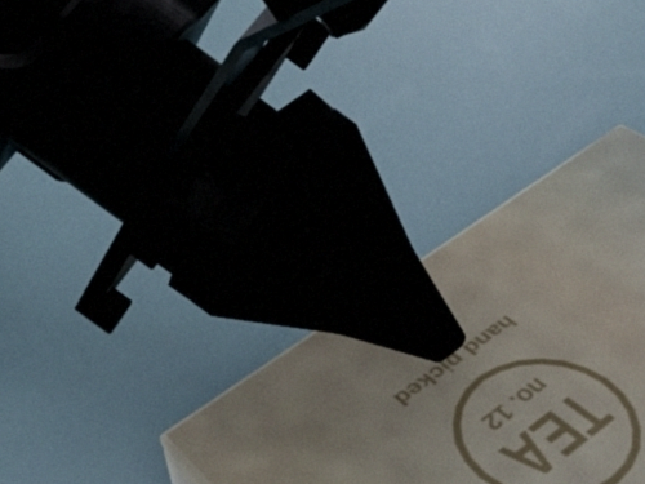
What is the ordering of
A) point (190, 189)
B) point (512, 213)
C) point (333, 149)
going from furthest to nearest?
point (512, 213)
point (333, 149)
point (190, 189)

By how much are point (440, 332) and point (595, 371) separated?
0.056 meters

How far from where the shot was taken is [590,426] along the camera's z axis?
13.35 inches

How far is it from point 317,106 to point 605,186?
0.142m

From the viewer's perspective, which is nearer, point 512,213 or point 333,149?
point 333,149

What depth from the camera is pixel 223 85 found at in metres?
0.291

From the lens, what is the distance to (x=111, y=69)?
0.304 metres

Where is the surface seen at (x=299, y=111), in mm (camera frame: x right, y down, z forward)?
(-7, -38, 321)

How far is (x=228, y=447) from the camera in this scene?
345 millimetres

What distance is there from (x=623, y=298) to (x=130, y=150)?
0.174m

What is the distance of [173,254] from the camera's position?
28.8cm

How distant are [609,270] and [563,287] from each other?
0.057ft

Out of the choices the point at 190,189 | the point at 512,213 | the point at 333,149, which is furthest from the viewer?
the point at 512,213

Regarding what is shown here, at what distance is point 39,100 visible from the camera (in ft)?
1.007

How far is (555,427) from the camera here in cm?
34.0

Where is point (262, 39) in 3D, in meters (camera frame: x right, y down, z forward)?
(-0.015, -0.050, 0.275)

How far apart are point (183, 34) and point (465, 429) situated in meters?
0.146

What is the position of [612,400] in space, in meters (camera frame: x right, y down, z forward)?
(0.088, 0.049, 0.346)

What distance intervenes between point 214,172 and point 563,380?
0.134 m

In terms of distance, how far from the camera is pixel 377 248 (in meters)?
0.320

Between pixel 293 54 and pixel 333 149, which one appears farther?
pixel 293 54

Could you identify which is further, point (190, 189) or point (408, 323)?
point (408, 323)

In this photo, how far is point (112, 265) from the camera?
0.300 meters
